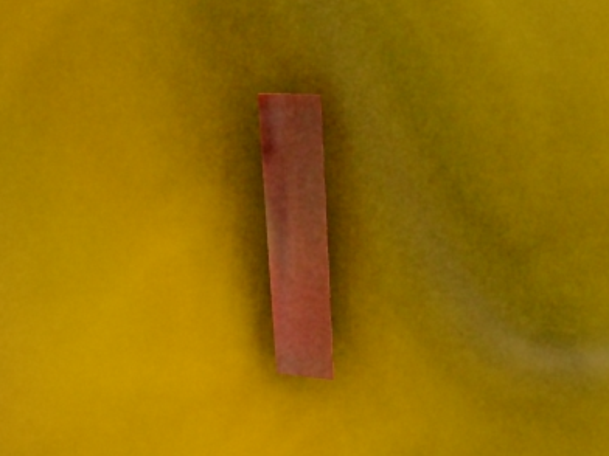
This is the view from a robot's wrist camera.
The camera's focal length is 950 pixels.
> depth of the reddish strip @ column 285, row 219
15.0 centimeters
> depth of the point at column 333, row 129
15.0 centimeters
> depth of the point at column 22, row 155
13.2 centimeters
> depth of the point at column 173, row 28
14.8 centimeters
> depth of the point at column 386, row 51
11.9 centimeters
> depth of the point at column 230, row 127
16.0 centimeters
